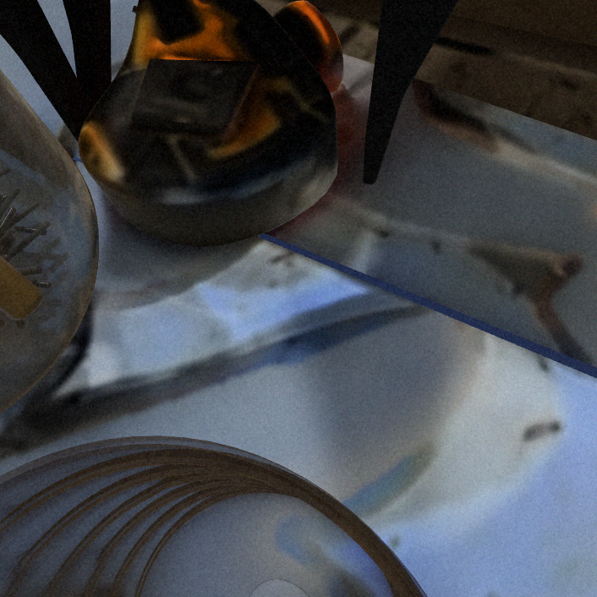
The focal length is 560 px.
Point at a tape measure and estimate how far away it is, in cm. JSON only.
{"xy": [187, 83], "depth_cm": 15.6}
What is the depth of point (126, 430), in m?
0.15
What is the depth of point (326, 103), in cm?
15.5
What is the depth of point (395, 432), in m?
0.15
